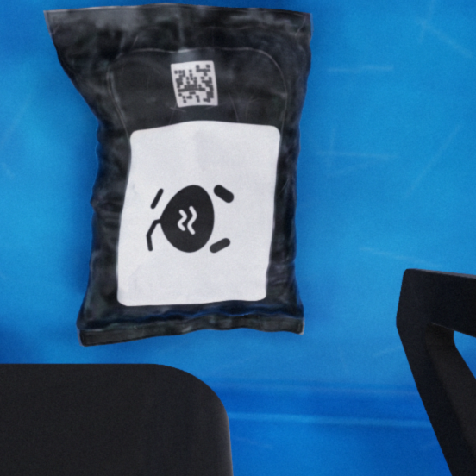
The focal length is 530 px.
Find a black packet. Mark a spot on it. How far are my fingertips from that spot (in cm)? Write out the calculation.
Where the fingertips would meet: pixel (195, 297), depth: about 11.9 cm
Black packet: pixel (177, 66), depth: about 16.1 cm
Ahead = object depth - fingertip depth = 16.1 - 11.9 = 4.2 cm
Right of the fingertips: about -0.6 cm
Down from the fingertips: about -6.6 cm
Total distance = sqrt(ahead^2 + right^2 + down^2) = sqrt(4.2^2 + (-0.6)^2 + (-6.6)^2) = 7.8 cm
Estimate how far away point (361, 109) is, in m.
0.193
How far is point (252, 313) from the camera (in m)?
0.208
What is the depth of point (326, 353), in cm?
23.3
